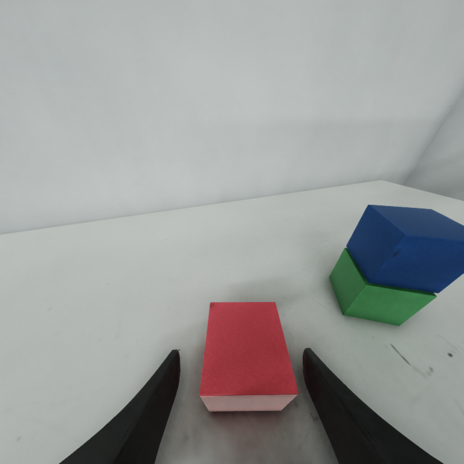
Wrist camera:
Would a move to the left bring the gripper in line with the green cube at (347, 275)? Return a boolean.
False
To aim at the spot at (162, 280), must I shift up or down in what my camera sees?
Up.
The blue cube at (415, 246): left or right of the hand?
Right.
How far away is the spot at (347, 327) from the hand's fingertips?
11.2 centimeters.
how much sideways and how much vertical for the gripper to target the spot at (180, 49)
8.4 centimeters to the left, 34.7 centimeters up.
